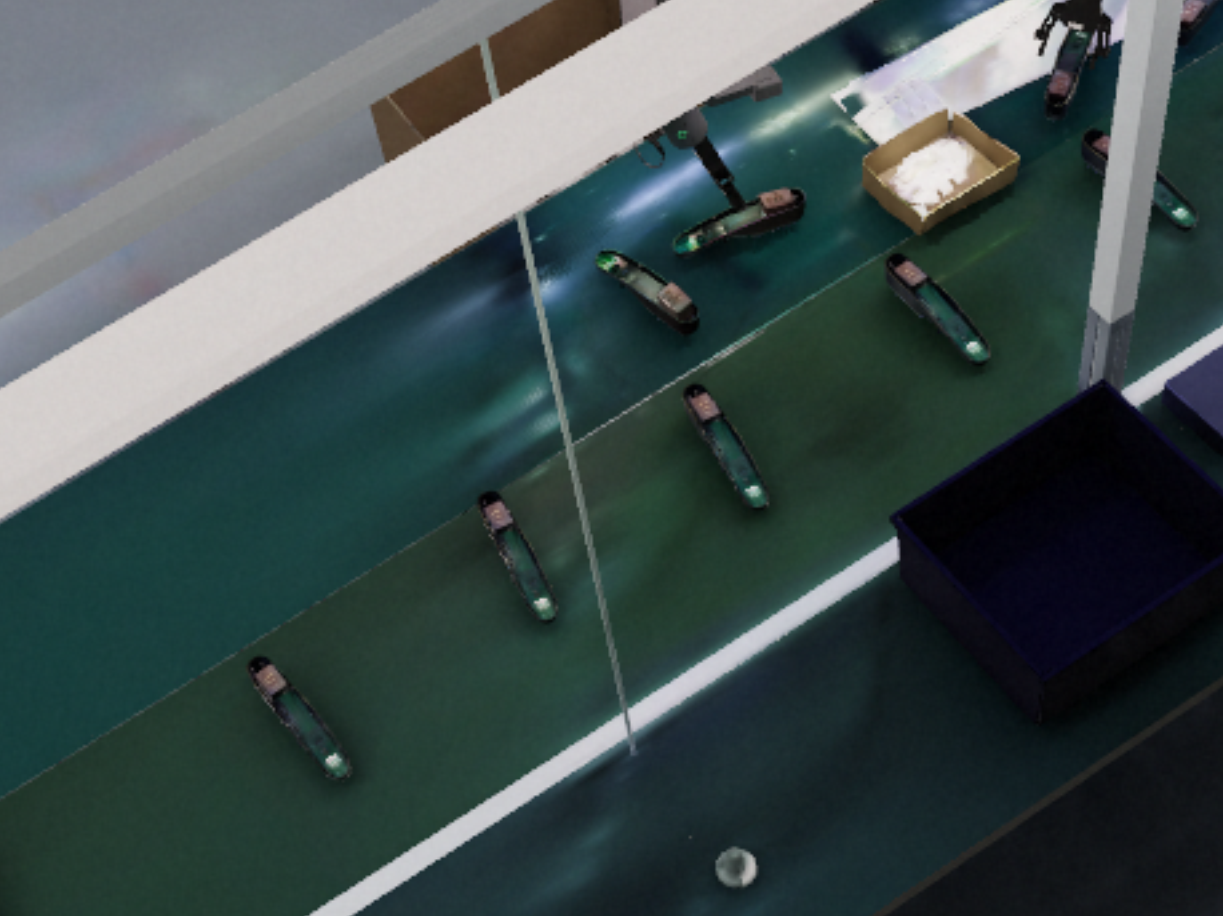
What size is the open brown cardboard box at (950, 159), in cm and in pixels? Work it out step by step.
Actual size ≈ 18.8 cm
Edges: (878, 201), (990, 137)
Size in the image = √((990 - 878)² + (201 - 137)²) = 129 px
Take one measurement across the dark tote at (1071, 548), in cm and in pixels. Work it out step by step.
Actual size ≈ 37.1 cm
Edges: (948, 631), (1198, 464)
Size in the image = √((1198 - 948)² + (631 - 464)²) = 301 px
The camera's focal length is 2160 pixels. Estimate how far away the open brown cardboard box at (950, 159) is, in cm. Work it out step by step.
Depth = focal length × actual size / size in the image = 2160 × 18.8 / 129 = 314.8 cm
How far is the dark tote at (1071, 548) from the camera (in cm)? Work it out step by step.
Depth = focal length × actual size / size in the image = 2160 × 37.1 / 301 = 266.2 cm
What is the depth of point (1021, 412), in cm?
296.6
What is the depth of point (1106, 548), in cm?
281.7
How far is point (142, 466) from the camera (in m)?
3.182
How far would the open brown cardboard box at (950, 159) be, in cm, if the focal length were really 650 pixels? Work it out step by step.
Depth = focal length × actual size / size in the image = 650 × 18.8 / 129 = 94.7 cm
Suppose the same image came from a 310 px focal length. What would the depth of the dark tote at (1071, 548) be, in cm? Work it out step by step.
Depth = focal length × actual size / size in the image = 310 × 37.1 / 301 = 38.2 cm
